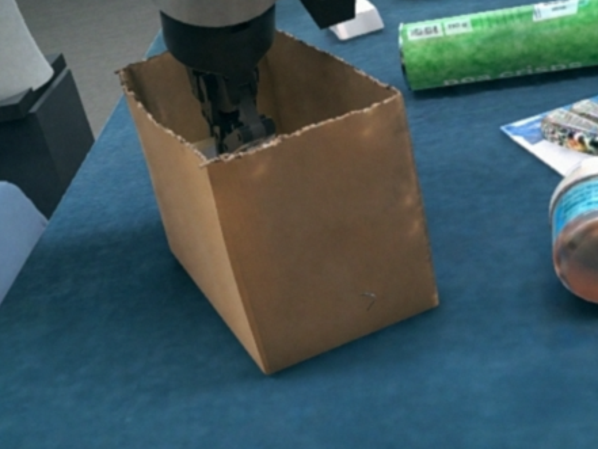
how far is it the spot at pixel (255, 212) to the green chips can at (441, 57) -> 17 in.
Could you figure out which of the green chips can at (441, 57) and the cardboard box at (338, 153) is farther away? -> The green chips can.
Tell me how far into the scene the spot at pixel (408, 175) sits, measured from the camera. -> 26 in.
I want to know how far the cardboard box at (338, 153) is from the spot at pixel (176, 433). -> 8 in.
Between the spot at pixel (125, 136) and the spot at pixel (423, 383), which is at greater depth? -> The spot at pixel (125, 136).
